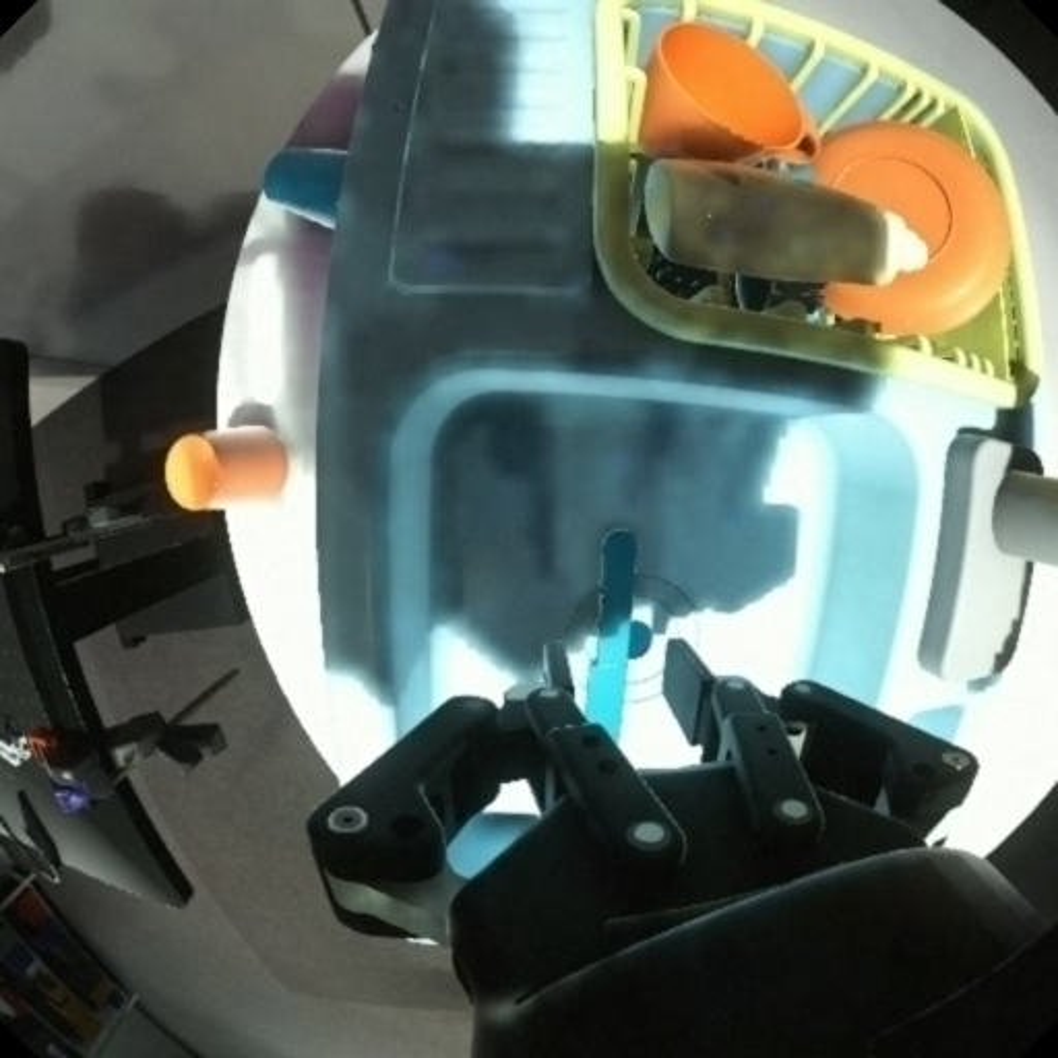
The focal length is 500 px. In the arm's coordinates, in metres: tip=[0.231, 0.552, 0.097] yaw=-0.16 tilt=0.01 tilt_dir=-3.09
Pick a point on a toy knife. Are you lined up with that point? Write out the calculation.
Toy knife: pixel (610, 695)
Spot straight below the gripper: (603, 638)
Gap right in the image ≈ 0.004 m
Gap up in the image ≈ -0.027 m
Image right, in the arm's axes = (cos(yaw), sin(yaw)) = (cos(-0.16), sin(-0.16)) = (0.987, -0.159)
Image up, in the arm's axes = (-sin(yaw), cos(yaw)) = (0.159, 0.987)
Move = gap right * image right + gap up * image up = 0.004 * (0.987, -0.159) + (-0.027) * (0.159, 0.987) = (0.000, -0.027) m
Goal = tip + move = (0.231, 0.552) + (0.000, -0.027) = (0.231, 0.525) m
Distance to move = sqrt(0.000^2 + (-0.027)^2) = 0.027 m
Lined up (within 0.02 m)? 0.027 >= 0.02, so no
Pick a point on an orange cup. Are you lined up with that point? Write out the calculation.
Orange cup: pixel (249, 451)
Spot straight below the gripper: (603, 638)
Gap right in the image ≈ -0.150 m
Gap up in the image ≈ 0.074 m
Image right, in the arm's axes = (cos(yaw), sin(yaw)) = (cos(-0.16), sin(-0.16)) = (0.987, -0.159)
Image up, in the arm's axes = (-sin(yaw), cos(yaw)) = (0.159, 0.987)
Move = gap right * image right + gap up * image up = -0.150 * (0.987, -0.159) + 0.074 * (0.159, 0.987) = (-0.136, 0.097) m
Goal = tip + move = (0.231, 0.552) + (-0.136, 0.097) = (0.095, 0.649) m
Distance to move = sqrt((-0.136)^2 + 0.097^2) = 0.167 m
Lined up (within 0.02 m)? 0.167 >= 0.02, so no
